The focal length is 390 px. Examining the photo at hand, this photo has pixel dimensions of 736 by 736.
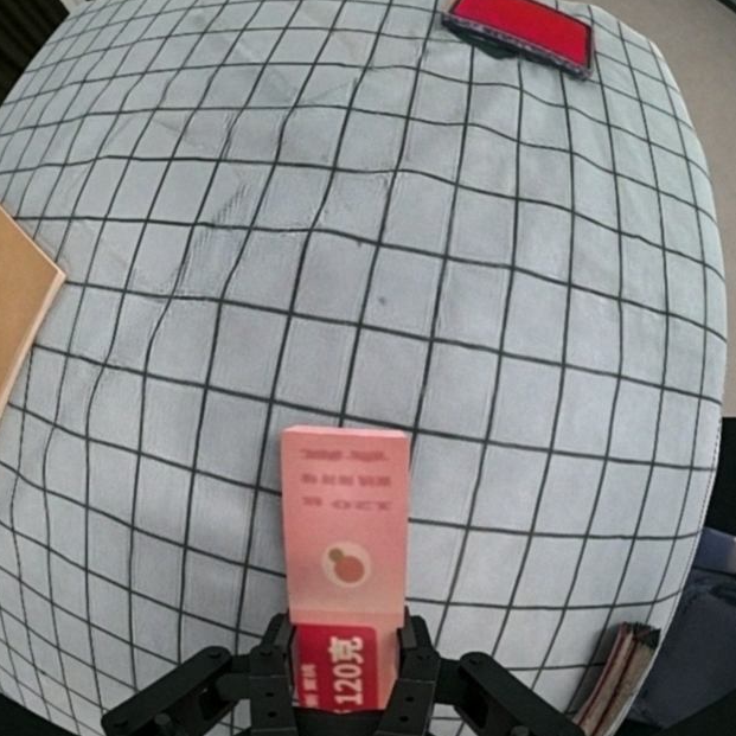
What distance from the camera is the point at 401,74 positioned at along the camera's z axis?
0.716 ft

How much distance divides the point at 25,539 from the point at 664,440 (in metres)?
0.448

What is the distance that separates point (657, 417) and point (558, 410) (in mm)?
75

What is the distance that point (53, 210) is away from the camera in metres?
0.218

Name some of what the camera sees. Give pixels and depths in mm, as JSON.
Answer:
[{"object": "toothpaste box", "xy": [344, 624], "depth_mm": 136}, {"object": "folding fan", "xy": [607, 708], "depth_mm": 156}, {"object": "red rectangular box", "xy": [546, 23], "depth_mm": 216}]

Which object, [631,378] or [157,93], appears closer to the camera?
[631,378]

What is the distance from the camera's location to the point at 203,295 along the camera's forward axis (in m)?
0.201

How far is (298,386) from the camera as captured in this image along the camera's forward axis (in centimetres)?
20.4

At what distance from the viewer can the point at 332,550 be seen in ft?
0.455

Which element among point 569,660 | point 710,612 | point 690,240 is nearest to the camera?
point 569,660

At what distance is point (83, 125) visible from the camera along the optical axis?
22.1 cm

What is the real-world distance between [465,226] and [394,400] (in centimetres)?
10.7

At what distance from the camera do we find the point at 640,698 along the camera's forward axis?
0.306m

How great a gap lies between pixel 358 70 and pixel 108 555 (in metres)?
0.369

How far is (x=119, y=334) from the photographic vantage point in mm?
208

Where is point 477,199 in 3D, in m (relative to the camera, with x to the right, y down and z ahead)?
(0.065, -0.100, 0.214)

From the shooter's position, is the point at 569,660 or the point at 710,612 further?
the point at 710,612

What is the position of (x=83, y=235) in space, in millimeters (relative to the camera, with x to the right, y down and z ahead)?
(-199, -93, 215)
